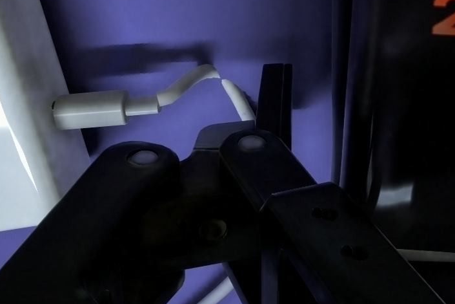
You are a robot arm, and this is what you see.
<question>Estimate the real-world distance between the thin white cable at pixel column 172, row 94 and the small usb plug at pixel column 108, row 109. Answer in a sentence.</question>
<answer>As the crow flies, the thin white cable at pixel column 172, row 94 to the small usb plug at pixel column 108, row 109 is 0.6 in.</answer>
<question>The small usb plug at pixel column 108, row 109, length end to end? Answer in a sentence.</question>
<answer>The estimate for the length of the small usb plug at pixel column 108, row 109 is 1.0 in.</answer>
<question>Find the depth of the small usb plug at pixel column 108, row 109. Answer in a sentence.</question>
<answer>The small usb plug at pixel column 108, row 109 sits 6.1 in from the camera.</answer>
